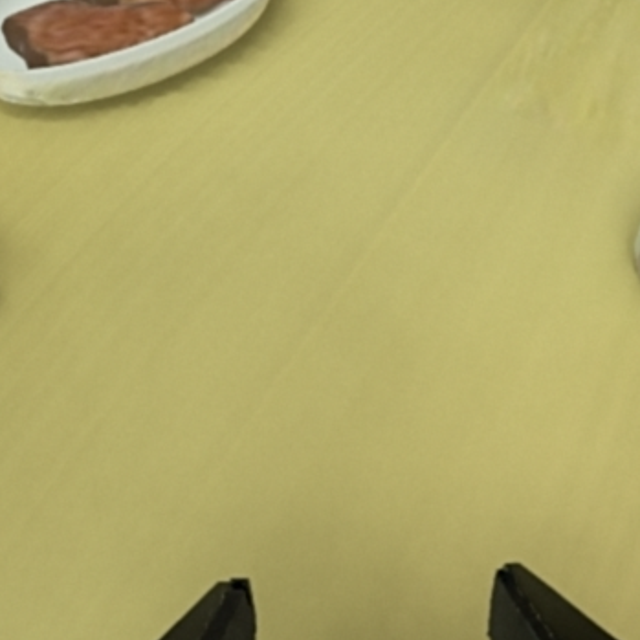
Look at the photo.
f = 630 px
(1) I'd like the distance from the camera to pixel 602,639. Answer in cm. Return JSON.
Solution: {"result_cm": 6.0}
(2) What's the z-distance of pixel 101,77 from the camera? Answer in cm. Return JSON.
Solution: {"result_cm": 27.9}
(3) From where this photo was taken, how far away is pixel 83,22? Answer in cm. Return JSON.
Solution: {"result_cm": 30.7}
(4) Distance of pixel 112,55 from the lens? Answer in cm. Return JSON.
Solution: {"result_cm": 26.9}
